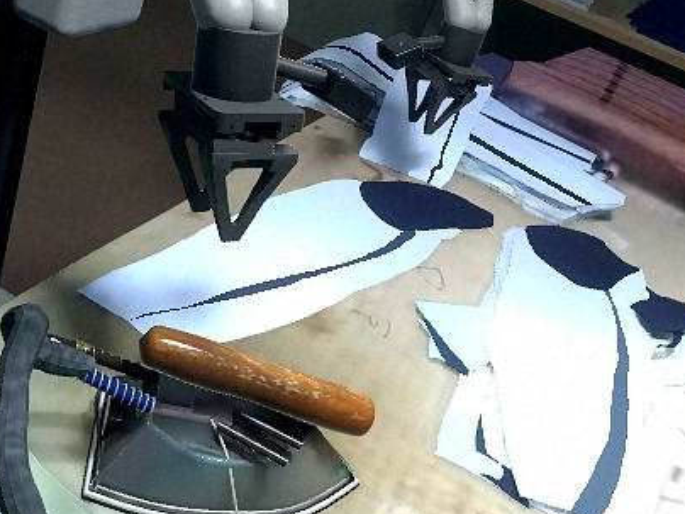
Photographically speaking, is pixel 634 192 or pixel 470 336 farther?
pixel 634 192

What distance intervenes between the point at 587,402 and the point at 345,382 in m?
0.27

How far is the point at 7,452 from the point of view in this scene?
0.42 m

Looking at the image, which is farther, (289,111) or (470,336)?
(470,336)

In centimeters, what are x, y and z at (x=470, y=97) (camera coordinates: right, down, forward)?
(16.2, -20.3, 109.0)

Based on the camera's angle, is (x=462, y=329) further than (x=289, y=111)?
Yes

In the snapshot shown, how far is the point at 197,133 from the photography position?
550mm

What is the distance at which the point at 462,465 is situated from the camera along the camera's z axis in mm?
736

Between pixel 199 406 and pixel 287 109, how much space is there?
0.718 feet

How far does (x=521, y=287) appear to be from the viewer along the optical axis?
3.417 feet

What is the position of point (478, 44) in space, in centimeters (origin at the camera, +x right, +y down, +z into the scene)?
(16.8, -26.2, 105.7)

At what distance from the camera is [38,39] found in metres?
1.12

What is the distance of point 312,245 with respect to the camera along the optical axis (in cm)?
95.8

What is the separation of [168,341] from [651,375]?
2.041 feet

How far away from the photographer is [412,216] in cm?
111.3

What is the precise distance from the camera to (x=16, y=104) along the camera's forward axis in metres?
1.14

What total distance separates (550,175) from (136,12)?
0.66m
